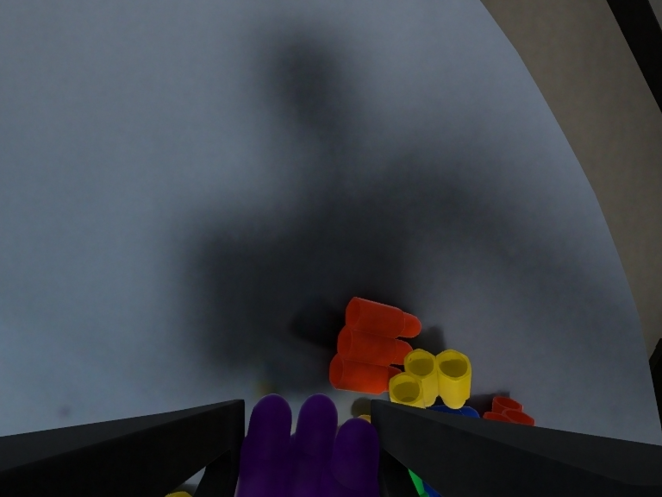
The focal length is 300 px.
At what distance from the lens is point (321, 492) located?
0.079 meters

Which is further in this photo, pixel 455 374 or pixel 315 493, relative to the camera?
pixel 455 374

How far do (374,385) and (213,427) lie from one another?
0.316ft

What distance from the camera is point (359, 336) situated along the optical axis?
0.139 m

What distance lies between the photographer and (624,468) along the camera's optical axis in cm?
2.4

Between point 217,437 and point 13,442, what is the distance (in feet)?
0.129

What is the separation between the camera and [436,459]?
0.046 meters

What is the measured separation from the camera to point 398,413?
62 mm

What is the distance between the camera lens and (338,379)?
14.5cm

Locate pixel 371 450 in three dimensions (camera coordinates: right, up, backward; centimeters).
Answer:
(0.9, -5.0, -7.5)

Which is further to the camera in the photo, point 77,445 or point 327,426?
point 327,426

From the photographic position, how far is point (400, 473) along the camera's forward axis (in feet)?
0.237

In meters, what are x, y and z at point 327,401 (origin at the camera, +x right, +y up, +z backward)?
(-0.002, -0.045, -0.087)

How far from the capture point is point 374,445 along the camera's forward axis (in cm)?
7.6

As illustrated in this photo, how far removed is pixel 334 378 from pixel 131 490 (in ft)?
0.388

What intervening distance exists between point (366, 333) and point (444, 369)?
1.83 inches

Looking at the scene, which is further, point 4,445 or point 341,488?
point 341,488
